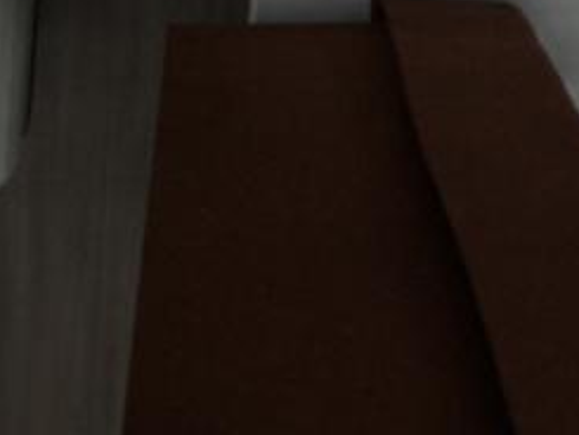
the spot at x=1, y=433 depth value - 1.56m.
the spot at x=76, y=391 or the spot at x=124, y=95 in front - The spot at x=124, y=95.
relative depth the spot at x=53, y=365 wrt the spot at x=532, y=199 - 1.19m.
